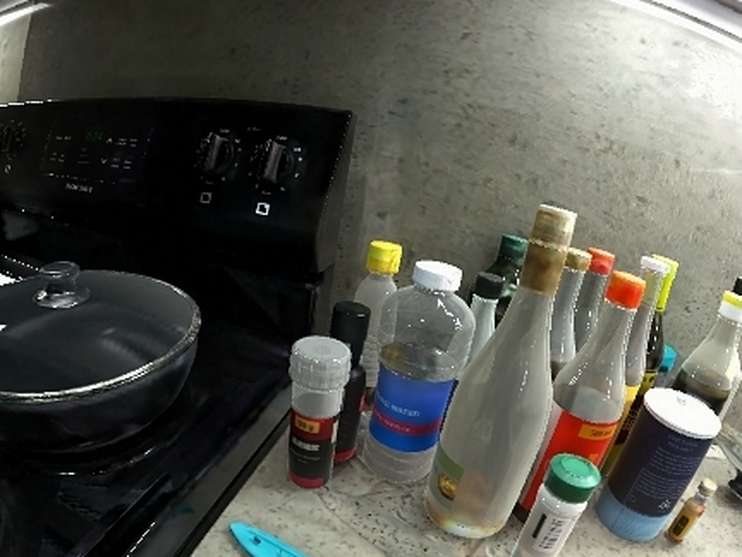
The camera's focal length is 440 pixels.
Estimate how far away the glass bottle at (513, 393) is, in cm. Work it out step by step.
Real span ~ 7.4 cm
Endpoints: (462, 376), (551, 406)
Span in pixels = sqrt((551 - 462)**2 + (406 - 376)**2) = 94 px
Depth = focal length * real span / span in pixels = 440 * 7.4 / 94 = 34.6 cm
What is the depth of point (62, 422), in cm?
22.6
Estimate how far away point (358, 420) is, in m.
0.42
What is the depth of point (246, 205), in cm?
44.3
